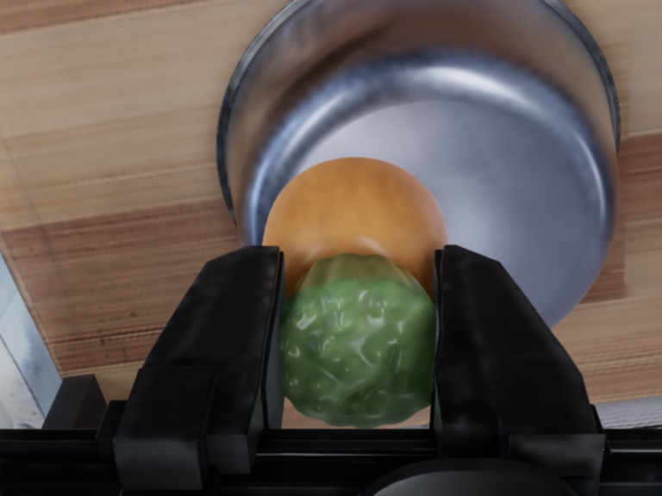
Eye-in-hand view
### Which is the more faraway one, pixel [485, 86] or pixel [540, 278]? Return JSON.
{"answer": "pixel [540, 278]"}

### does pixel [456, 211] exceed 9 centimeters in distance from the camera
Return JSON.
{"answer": true}

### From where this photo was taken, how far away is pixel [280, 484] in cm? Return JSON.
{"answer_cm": 10.3}

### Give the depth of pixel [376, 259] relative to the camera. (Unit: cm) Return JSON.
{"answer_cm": 13.6}

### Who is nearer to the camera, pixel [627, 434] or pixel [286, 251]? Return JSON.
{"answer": "pixel [627, 434]"}

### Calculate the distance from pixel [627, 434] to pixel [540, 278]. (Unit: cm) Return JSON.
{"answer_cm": 9.9}

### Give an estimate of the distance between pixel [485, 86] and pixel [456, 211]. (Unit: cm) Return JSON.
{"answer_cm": 3.2}

